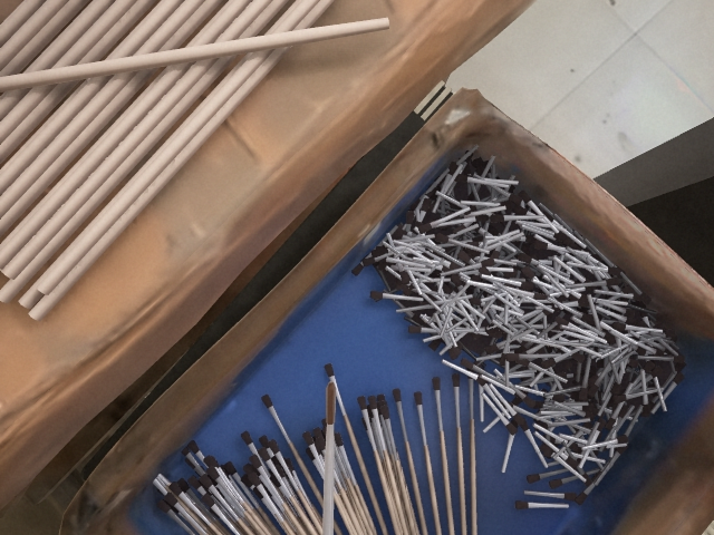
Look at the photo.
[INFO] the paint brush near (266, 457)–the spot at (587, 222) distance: 11.5 in
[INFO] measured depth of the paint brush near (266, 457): 15.2 in
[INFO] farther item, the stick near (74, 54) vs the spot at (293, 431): the spot at (293, 431)
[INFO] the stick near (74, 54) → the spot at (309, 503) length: 13.6 in
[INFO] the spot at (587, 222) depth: 15.4 in
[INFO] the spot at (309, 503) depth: 15.7 in
